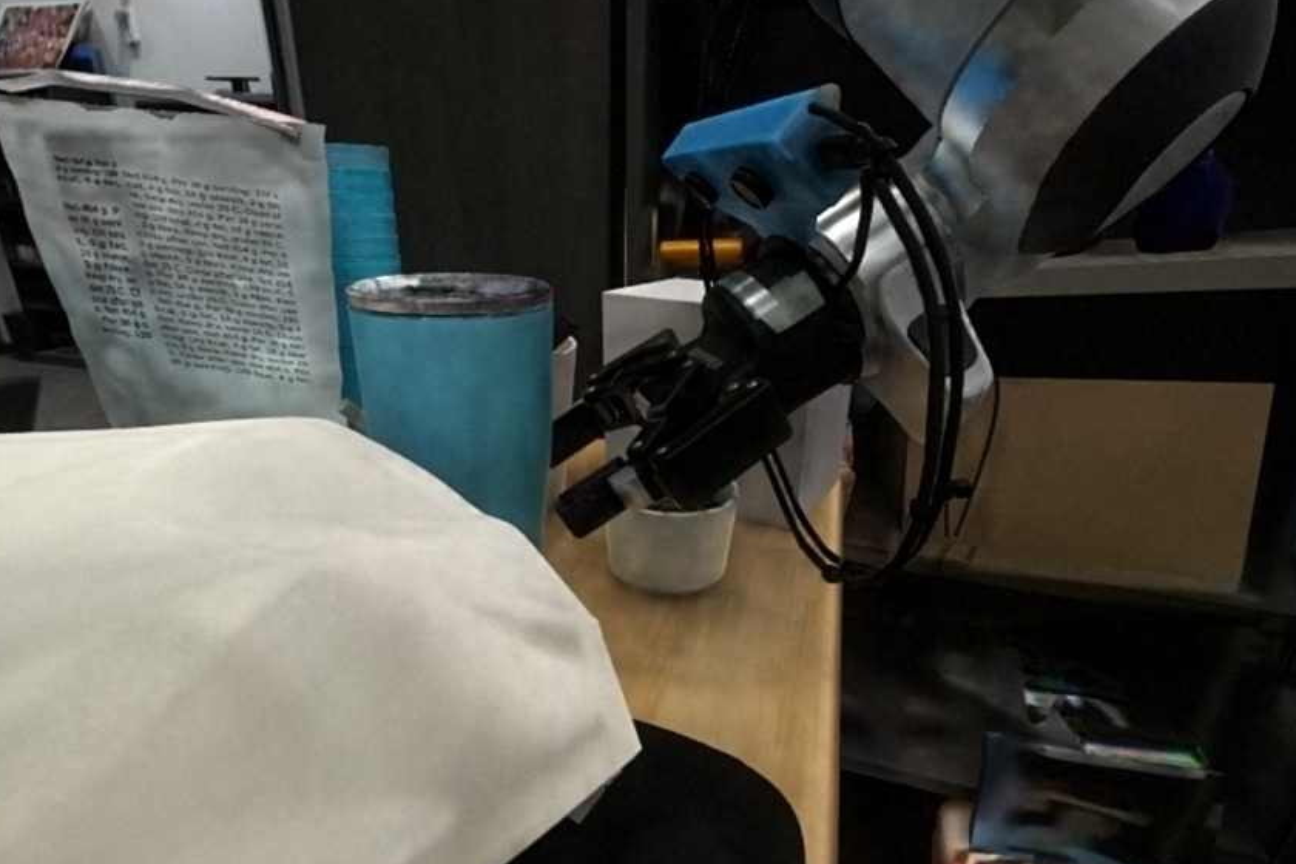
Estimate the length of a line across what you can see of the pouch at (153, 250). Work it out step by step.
Real size ≈ 21.5 cm
Edge pixels: (43, 259), (331, 238)
Apparent size = √((331 - 43)² + (259 - 238)²) = 289 px
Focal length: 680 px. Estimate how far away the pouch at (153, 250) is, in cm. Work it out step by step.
Distance = focal length × real size / apparent size = 680 × 21.5 / 289 = 50.6 cm
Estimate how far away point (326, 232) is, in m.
0.485
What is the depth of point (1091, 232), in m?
0.268
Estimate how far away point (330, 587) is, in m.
0.141
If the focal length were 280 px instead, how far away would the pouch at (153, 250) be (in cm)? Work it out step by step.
Distance = focal length × real size / apparent size = 280 × 21.5 / 289 = 20.8 cm
